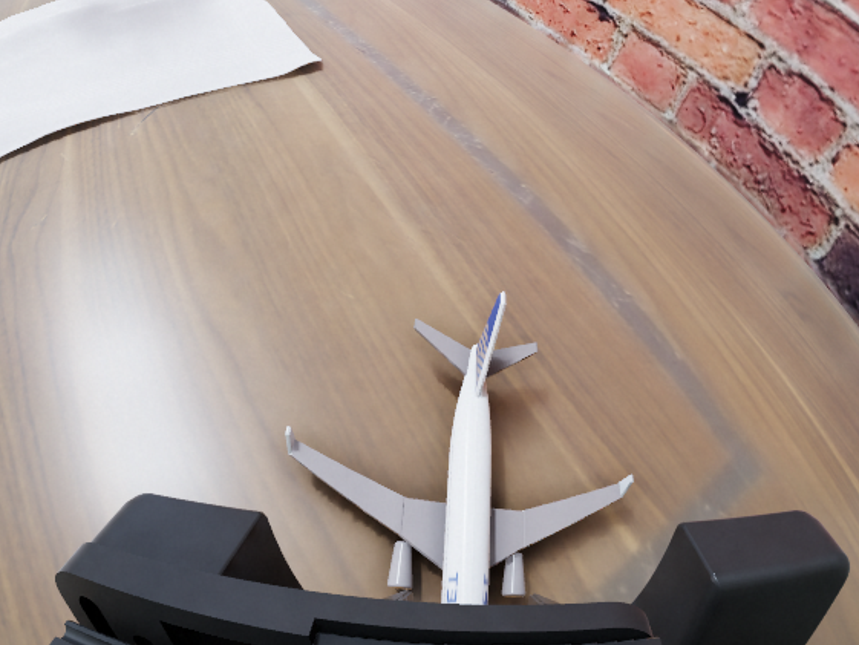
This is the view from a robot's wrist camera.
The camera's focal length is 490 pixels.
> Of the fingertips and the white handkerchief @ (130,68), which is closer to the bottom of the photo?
The fingertips are nearer the bottom of the photo than the white handkerchief @ (130,68).
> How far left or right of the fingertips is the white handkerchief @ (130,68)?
0.281 metres to the left, roughly.
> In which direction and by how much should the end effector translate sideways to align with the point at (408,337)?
0.030 metres to the left, roughly.
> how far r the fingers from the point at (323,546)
approx 0.054 metres
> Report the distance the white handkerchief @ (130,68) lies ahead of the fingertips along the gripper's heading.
Approx. 0.230 metres.
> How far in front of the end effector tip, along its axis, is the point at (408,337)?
0.095 metres.
